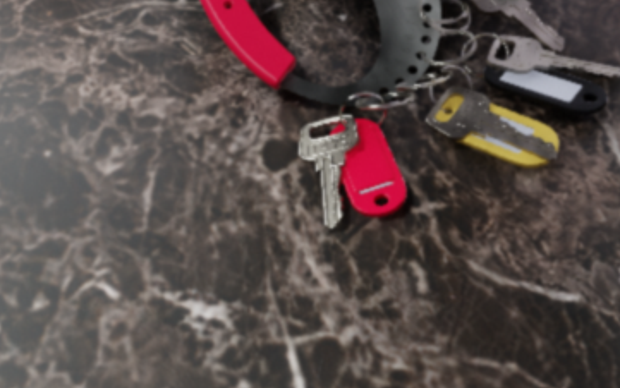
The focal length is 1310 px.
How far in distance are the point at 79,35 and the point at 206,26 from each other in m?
0.056

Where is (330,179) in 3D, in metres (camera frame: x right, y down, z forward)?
(0.008, -0.005, 0.498)

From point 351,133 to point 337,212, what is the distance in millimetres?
36

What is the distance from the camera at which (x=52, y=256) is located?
1.613 ft

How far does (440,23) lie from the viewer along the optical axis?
0.540 meters

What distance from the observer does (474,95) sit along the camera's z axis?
1.688ft

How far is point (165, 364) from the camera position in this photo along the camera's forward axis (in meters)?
0.455

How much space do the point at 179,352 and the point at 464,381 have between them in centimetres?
10.0

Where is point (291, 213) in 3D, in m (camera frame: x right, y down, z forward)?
(-0.007, 0.007, 0.494)

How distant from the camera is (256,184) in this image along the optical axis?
50.5 centimetres

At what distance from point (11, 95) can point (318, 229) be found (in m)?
0.154

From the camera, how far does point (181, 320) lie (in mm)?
467

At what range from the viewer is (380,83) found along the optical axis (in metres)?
0.527

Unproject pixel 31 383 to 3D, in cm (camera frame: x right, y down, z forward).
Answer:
(-9.8, 6.7, 45.5)

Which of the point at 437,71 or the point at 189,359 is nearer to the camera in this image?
the point at 189,359

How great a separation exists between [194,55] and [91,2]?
0.204 feet

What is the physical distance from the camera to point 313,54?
1.799 feet

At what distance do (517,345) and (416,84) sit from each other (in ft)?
0.382

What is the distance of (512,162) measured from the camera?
497 millimetres
